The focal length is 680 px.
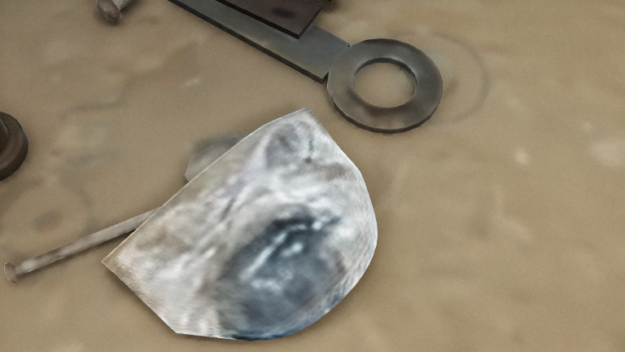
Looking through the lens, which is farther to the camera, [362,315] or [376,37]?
[376,37]

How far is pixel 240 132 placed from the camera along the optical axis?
0.740 ft

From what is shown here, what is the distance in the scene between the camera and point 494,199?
0.705ft

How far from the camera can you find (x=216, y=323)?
0.606 feet

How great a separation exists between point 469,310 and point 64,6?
0.586 feet

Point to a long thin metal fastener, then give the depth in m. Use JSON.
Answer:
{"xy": [66, 252], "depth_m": 0.197}

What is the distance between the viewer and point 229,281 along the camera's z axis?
186mm

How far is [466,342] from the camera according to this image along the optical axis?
191 mm

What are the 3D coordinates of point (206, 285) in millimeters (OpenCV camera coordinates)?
(-29, 30, 189)

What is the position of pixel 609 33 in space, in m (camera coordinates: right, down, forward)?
(0.109, -0.052, 0.252)

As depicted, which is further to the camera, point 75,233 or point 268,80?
point 268,80

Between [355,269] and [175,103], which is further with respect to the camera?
[175,103]

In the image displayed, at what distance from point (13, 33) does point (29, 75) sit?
0.021m

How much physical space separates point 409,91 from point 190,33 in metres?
0.082

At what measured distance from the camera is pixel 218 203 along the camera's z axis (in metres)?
0.201

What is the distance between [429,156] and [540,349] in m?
0.068

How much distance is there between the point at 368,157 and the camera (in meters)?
0.222

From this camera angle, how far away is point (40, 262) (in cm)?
19.5
